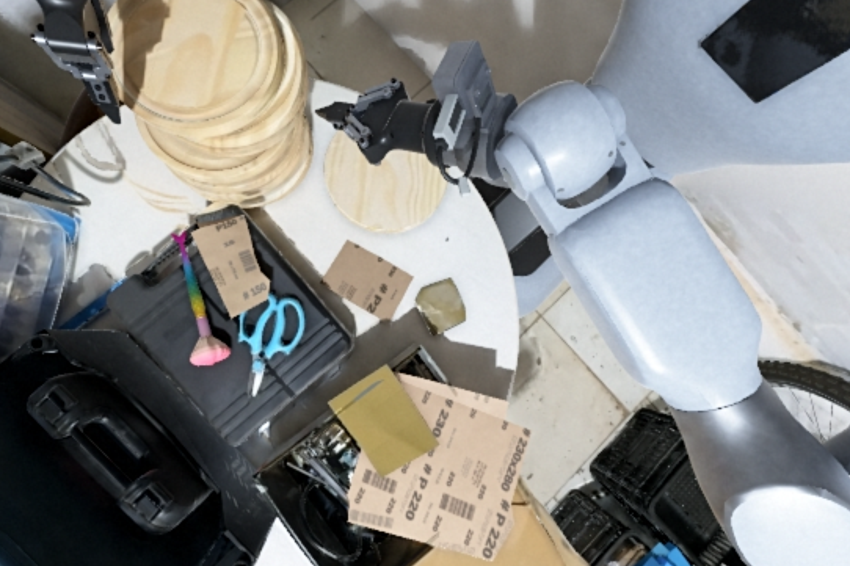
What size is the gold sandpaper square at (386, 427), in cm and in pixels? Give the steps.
True size ≈ 12.9 cm
Endpoints: (357, 382), (410, 462)
Size in pixels = sqrt((410 - 357)^2 + (462 - 382)^2) = 96 px
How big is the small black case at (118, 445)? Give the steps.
True size ≈ 21.4 cm
Endpoints: (53, 378), (186, 515)
Size in pixels = sqrt((186 - 53)^2 + (515 - 378)^2) = 191 px
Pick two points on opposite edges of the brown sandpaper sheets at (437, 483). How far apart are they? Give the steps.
True size ≈ 18.7 cm
Endpoints: (421, 541), (460, 403)
Size in pixels = sqrt((460 - 421)^2 + (541 - 403)^2) = 143 px
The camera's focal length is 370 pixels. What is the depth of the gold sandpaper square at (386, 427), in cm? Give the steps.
Depth = focal length * true size / size in pixels = 370 * 12.9 / 96 = 49.7 cm
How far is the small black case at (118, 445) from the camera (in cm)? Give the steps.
Depth = focal length * true size / size in pixels = 370 * 21.4 / 191 = 41.5 cm
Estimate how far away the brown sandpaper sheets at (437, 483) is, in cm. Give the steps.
Depth = focal length * true size / size in pixels = 370 * 18.7 / 143 = 48.4 cm
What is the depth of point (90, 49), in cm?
28.8
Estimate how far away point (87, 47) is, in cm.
28.5
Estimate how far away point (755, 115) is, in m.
0.271
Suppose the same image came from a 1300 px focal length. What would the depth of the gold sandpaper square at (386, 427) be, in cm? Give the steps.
Depth = focal length * true size / size in pixels = 1300 * 12.9 / 96 = 174.7 cm
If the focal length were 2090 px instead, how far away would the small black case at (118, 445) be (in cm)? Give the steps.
Depth = focal length * true size / size in pixels = 2090 * 21.4 / 191 = 234.2 cm
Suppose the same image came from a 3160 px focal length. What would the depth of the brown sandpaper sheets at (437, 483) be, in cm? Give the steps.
Depth = focal length * true size / size in pixels = 3160 * 18.7 / 143 = 413.2 cm
